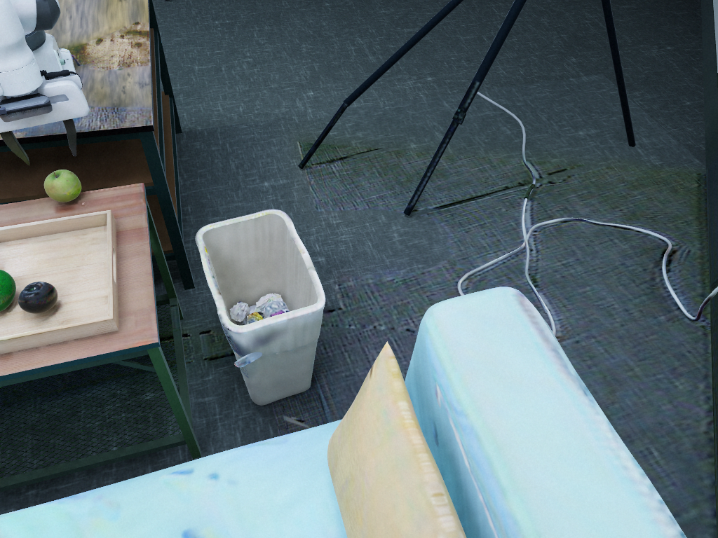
1. What distance is the black plum at (43, 302) from the camera at? No need to be exact.
99 cm, roughly.
2. Pick the nearer of the white trash bin at (263, 249) and the green apple at (55, 185).
The green apple sits closer.
3. Next: the yellow pillow at (396, 499) or the point at (166, 204), which is closer to the camera?
That's the yellow pillow at (396, 499).
